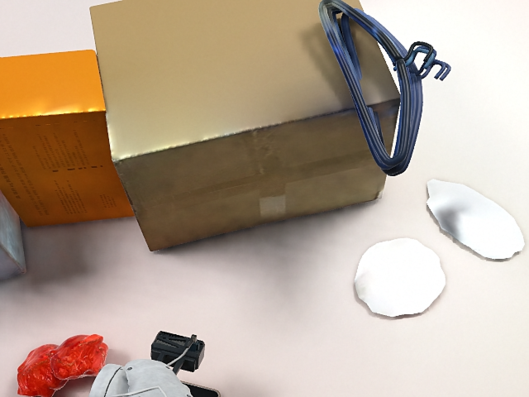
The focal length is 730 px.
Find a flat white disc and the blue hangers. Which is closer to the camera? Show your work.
Flat white disc: at (479, 230), depth ≈ 119.1 cm
Blue hangers: at (418, 81), depth ≈ 101.5 cm
Depths: 101.5 < 119.1
Closer: blue hangers
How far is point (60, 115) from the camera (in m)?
1.012
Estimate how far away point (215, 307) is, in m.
1.155
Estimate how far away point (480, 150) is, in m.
1.285
